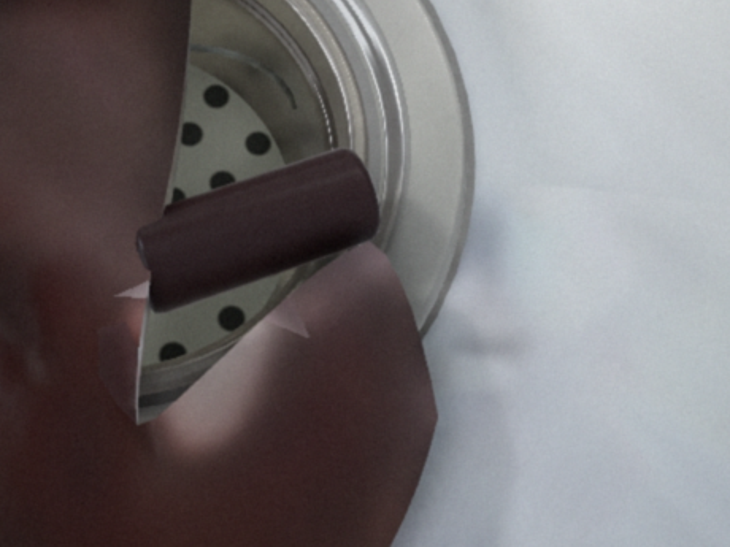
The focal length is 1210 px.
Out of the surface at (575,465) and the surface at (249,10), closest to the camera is the surface at (575,465).
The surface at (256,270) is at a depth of 16.6 cm.
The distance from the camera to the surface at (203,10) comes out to 20.7 cm.
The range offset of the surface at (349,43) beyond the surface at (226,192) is 2.8 cm.
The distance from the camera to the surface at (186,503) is 15.0 cm.
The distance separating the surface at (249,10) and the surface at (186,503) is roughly 8.8 cm.
